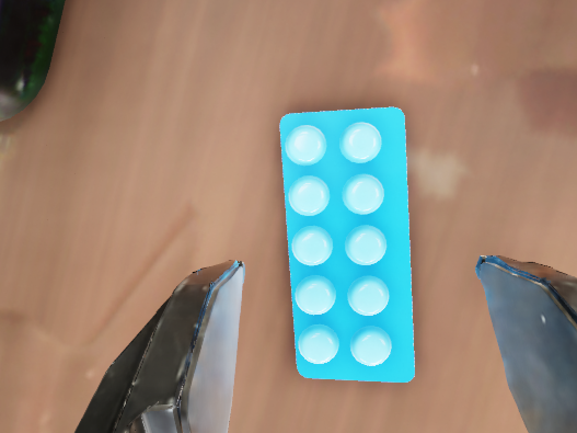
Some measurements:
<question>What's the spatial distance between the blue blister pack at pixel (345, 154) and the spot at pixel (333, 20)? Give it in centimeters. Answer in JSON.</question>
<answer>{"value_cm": 5}</answer>
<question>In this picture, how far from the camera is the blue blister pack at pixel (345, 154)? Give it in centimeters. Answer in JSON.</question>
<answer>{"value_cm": 15}</answer>
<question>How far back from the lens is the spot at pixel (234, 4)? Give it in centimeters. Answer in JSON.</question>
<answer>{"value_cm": 15}</answer>
